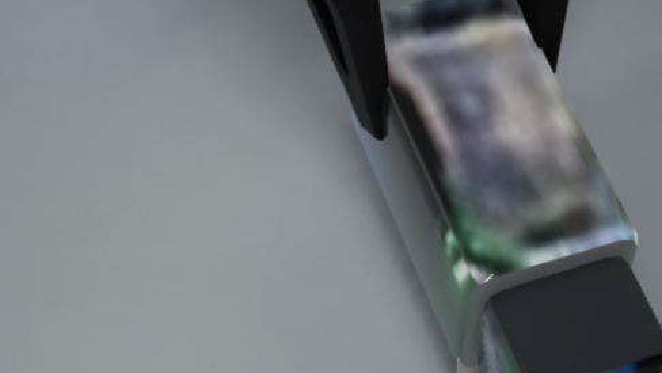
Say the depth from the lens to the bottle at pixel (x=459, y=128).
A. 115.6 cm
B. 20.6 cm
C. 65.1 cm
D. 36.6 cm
D. 36.6 cm
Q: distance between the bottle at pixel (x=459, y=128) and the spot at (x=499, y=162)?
1.2 cm
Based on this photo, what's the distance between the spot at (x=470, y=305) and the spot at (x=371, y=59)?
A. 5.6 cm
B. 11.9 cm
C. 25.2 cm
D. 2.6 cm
A. 5.6 cm
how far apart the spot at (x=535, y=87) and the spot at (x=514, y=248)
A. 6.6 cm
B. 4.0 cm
B. 4.0 cm
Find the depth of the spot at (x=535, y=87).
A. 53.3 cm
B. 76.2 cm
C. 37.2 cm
C. 37.2 cm
